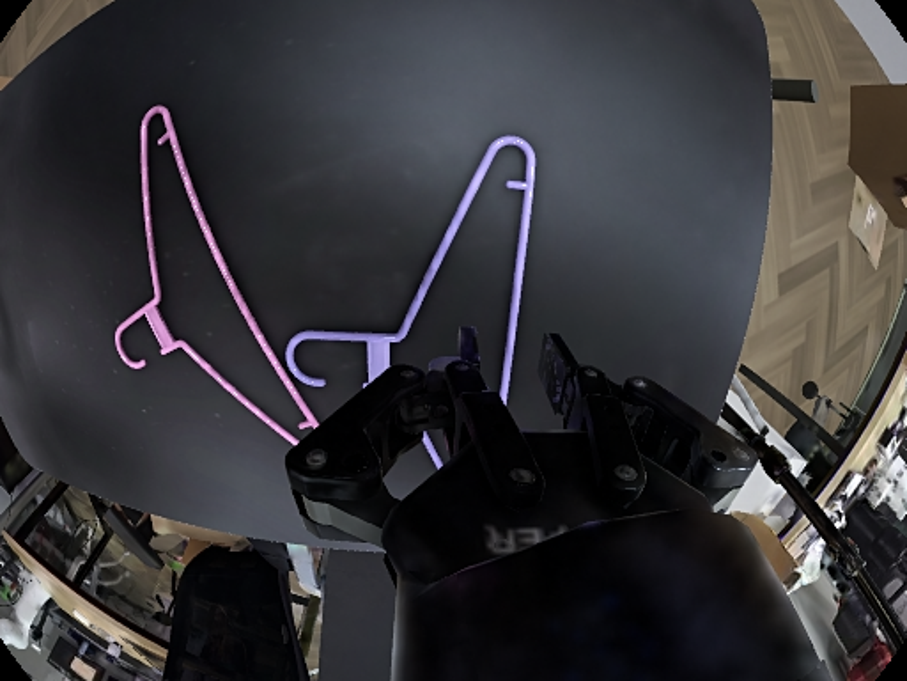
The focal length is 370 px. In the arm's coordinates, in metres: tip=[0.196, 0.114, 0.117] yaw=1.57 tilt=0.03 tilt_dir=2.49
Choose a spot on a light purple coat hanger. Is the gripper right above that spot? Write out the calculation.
Light purple coat hanger: pixel (381, 357)
Spot straight below the gripper: (479, 279)
Gap right in the picture ≈ -0.080 m
Gap up in the picture ≈ -0.070 m
Picture right, in the arm's axes = (cos(yaw), sin(yaw)) = (cos(1.57), sin(1.57)) = (0.001, 1.000)
Picture up, in the arm's axes = (-sin(yaw), cos(yaw)) = (-1.000, 0.001)
Move = gap right · picture right + gap up · picture up = -0.080 · (0.001, 1.000) + (-0.070) · (-1.000, 0.001) = (0.070, -0.080) m
Target = tip + move = (0.196, 0.114) + (0.070, -0.080) = (0.266, 0.034) m
Length of the move = √(0.070² + (-0.080)²) = 0.106 m
Lined up (within 0.02 m)? 0.106 ≥ 0.02, so no
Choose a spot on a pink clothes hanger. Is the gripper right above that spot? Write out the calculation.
Pink clothes hanger: pixel (156, 325)
Spot straight below the gripper: (479, 279)
Gap right in the picture ≈ -0.321 m
Gap up in the picture ≈ -0.049 m
Picture right, in the arm's axes = (cos(yaw), sin(yaw)) = (cos(1.57), sin(1.57)) = (0.001, 1.000)
Picture up, in the arm's axes = (-sin(yaw), cos(yaw)) = (-1.000, 0.001)
Move = gap right · picture right + gap up · picture up = -0.321 · (0.001, 1.000) + (-0.049) · (-1.000, 0.001) = (0.049, -0.321) m
Target = tip + move = (0.196, 0.114) + (0.049, -0.321) = (0.245, -0.207) m
Length of the move = √(0.049² + (-0.321)²) = 0.325 m
Lined up (within 0.02 m)? 0.325 ≥ 0.02, so no
